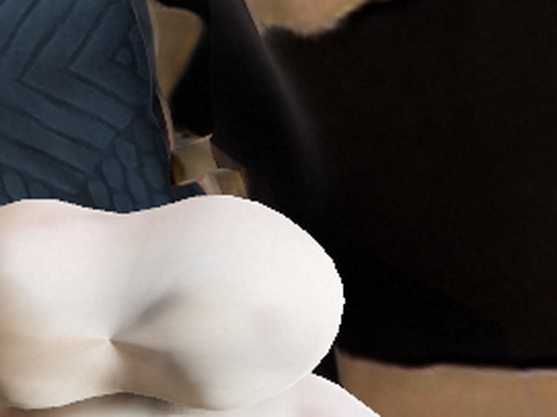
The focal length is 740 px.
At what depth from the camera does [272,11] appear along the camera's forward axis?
0.560 ft

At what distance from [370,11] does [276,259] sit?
4.53 inches

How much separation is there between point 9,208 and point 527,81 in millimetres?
132

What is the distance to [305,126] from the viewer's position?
19.9cm

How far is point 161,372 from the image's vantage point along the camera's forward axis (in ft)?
0.165

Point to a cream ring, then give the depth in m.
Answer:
(38, 311), 0.048 m

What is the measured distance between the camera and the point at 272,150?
225 millimetres

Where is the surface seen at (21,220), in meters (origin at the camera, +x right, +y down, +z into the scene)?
(-0.019, 0.001, 0.051)

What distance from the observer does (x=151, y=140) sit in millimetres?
301

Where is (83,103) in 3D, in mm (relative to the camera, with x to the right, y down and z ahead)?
(-78, -42, 290)

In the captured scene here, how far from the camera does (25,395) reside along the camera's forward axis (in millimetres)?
51

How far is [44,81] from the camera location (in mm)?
285

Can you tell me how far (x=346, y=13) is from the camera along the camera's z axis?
158mm
